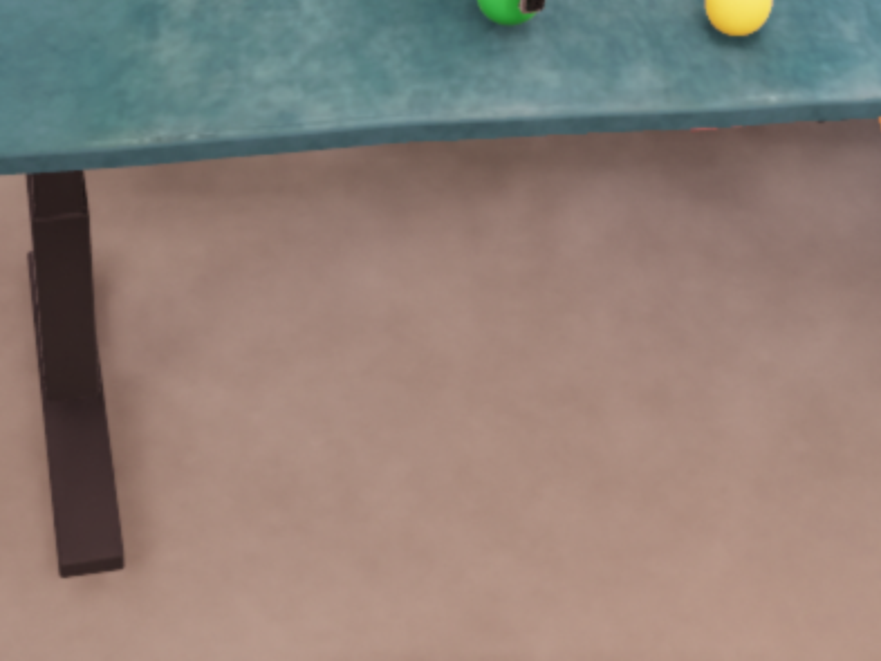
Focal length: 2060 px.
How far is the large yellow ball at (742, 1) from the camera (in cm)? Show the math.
Actual size ~ 6.0 cm
Endpoints: (706, 1), (771, 1)
Size in the image = 771 - 706 = 65 px
Depth = focal length * actual size / size in the image = 2060 * 6.0 / 65 = 190.2 cm
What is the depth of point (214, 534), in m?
2.308
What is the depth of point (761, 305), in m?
2.664
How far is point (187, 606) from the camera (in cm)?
224.0
